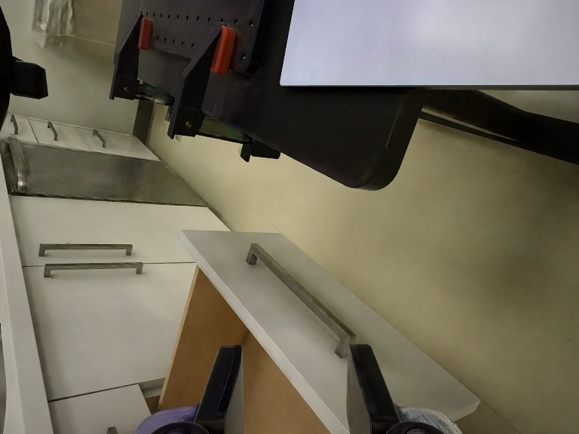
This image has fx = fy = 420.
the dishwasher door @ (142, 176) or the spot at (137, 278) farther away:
dishwasher door @ (142, 176)
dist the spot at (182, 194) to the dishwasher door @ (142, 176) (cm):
21.1
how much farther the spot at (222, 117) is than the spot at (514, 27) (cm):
20.7
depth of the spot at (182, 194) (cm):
187.0
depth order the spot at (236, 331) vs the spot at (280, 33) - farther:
spot at (236, 331)
